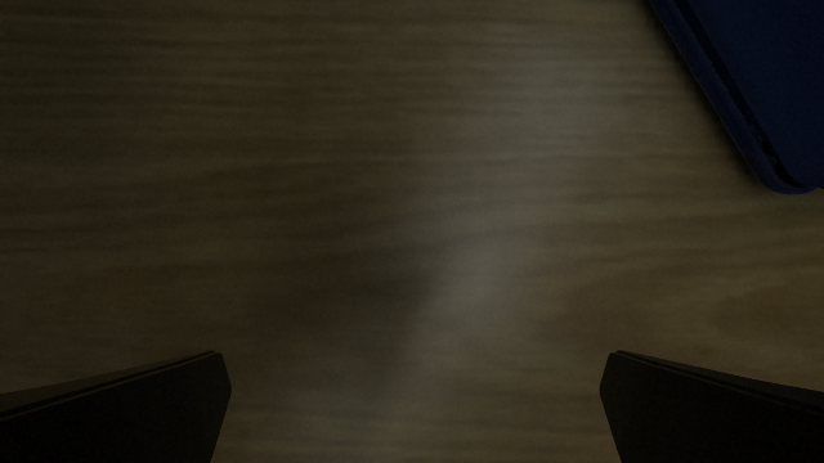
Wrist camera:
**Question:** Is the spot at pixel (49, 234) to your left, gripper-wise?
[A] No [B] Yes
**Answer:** B

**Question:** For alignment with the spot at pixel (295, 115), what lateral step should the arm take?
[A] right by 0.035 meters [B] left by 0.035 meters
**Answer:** B

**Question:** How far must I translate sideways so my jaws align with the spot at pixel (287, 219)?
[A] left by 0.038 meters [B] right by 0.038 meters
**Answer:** A

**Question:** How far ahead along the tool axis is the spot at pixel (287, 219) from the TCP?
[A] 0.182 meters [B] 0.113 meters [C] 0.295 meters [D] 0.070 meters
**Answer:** D

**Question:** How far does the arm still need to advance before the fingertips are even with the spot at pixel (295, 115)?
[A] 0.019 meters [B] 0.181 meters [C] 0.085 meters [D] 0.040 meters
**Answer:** C

